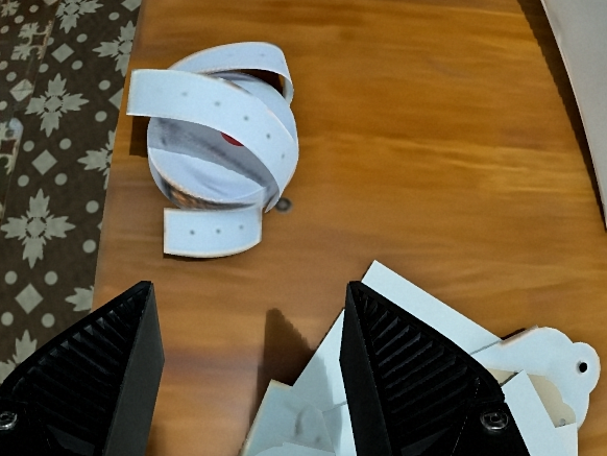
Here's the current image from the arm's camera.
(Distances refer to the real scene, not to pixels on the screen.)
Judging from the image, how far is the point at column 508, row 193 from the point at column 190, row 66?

Somewhere around 6.7 in.

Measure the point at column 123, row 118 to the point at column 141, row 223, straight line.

They're about 2.3 in apart.

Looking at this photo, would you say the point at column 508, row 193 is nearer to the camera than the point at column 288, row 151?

Nope

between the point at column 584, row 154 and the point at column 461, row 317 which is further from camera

That would be the point at column 584, row 154.

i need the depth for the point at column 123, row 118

Maybe 9.7 in.

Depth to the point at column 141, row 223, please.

It's about 9.0 in away.

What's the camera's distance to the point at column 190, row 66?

Maybe 9.2 in.

